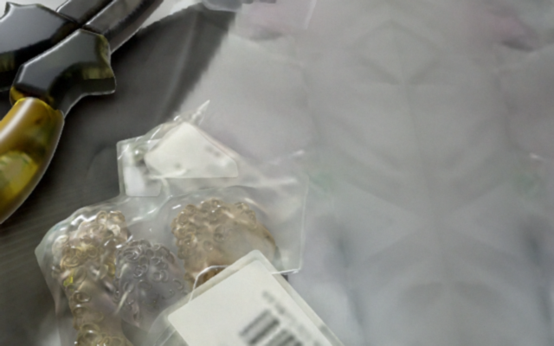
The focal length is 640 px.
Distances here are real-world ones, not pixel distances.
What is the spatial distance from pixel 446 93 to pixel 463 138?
1.9cm

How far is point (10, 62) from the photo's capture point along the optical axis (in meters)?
0.185

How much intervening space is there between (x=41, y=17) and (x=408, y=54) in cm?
12.3

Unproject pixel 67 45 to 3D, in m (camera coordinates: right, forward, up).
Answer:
(-0.062, 0.189, 0.038)

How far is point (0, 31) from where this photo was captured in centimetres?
18.9

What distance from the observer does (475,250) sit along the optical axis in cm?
18.8

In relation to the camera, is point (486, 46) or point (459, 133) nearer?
point (459, 133)

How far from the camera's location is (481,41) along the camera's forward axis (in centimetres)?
23.7

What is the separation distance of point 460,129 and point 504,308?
6.2 centimetres

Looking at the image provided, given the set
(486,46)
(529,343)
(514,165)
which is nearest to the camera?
(529,343)

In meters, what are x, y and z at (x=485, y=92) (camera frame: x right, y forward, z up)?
(0.073, 0.223, 0.028)

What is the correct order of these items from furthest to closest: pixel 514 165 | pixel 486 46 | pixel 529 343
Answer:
pixel 486 46, pixel 514 165, pixel 529 343

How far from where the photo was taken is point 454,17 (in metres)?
0.242

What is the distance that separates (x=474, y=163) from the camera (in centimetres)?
20.6

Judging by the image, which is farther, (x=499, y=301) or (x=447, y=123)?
(x=447, y=123)

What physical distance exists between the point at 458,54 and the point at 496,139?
38 millimetres

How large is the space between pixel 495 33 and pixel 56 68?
15.7 cm

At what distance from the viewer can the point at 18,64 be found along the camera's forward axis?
18.6 cm

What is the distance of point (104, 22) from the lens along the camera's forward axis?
0.198 metres

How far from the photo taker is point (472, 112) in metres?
0.217

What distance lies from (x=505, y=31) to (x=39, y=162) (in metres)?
0.173

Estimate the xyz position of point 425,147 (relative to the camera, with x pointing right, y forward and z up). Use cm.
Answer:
(4.8, 20.7, 0.8)

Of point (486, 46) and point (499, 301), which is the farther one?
point (486, 46)
